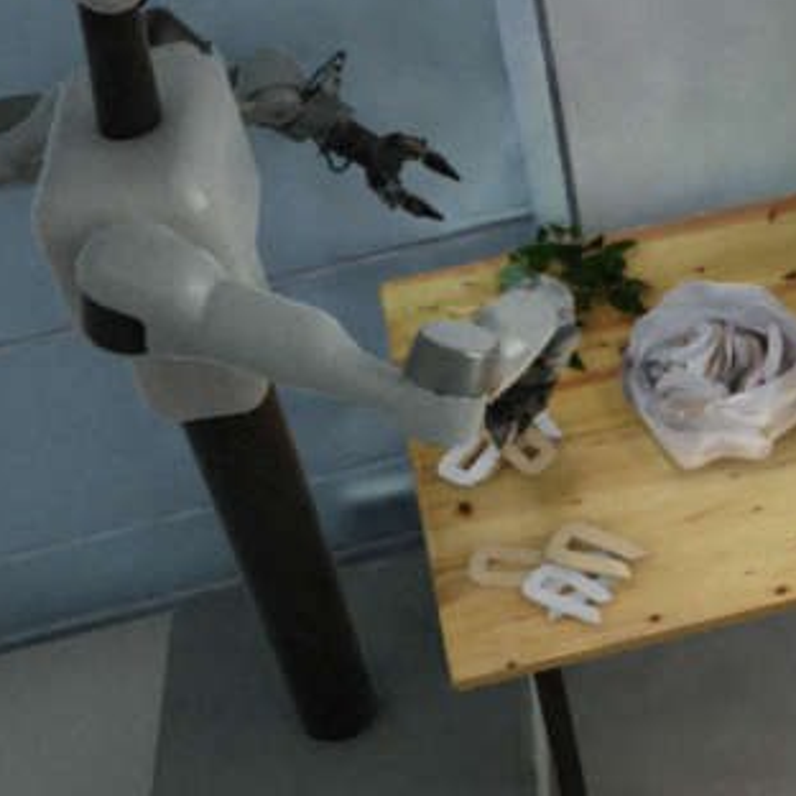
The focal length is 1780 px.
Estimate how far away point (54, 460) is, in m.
2.956
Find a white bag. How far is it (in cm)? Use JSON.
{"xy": [794, 394], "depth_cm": 239.7}
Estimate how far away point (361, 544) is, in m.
3.256
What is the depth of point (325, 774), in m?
2.666
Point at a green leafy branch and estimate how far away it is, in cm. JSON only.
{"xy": [598, 276], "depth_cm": 268.7}
